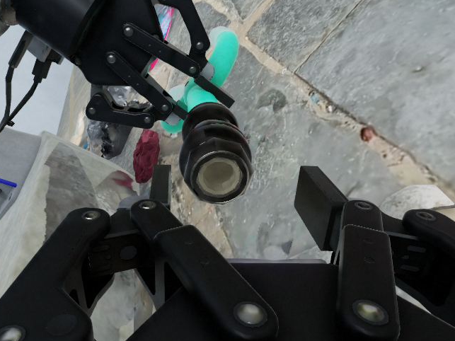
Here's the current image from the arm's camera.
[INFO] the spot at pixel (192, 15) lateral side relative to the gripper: left
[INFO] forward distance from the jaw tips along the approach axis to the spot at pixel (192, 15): 141 millimeters
